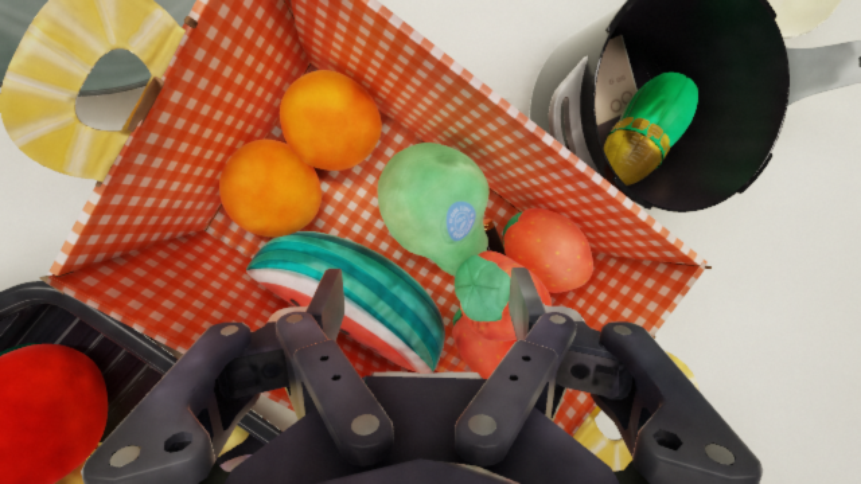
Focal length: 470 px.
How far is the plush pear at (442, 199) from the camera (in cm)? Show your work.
Actual span: about 6.0 cm
Opposite edges: (399, 243), (477, 166)
Span in pixels = sqrt((477 - 399)^2 + (243 - 166)^2) = 110 px
Depth = focal length * actual span / span in pixels = 470 * 6.0 / 110 = 25.6 cm
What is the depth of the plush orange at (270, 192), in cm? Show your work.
Actual span: about 5.5 cm
Opposite edges: (231, 157), (306, 224)
Span in pixels = sqrt((306 - 231)^2 + (224 - 157)^2) = 101 px
Depth = focal length * actual span / span in pixels = 470 * 5.5 / 101 = 25.6 cm
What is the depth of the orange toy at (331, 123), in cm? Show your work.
Actual span: about 5.6 cm
Opposite edges: (292, 84), (365, 157)
Span in pixels = sqrt((365 - 292)^2 + (157 - 84)^2) = 103 px
Depth = focal length * actual span / span in pixels = 470 * 5.6 / 103 = 25.6 cm
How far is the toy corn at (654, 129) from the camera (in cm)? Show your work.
Actual span: about 3.5 cm
Opposite edges: (625, 108), (673, 143)
Span in pixels = sqrt((673 - 625)^2 + (143 - 108)^2) = 59 px
Depth = focal length * actual span / span in pixels = 470 * 3.5 / 59 = 27.9 cm
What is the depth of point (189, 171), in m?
0.241
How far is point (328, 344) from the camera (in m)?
0.127
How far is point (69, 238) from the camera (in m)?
0.200
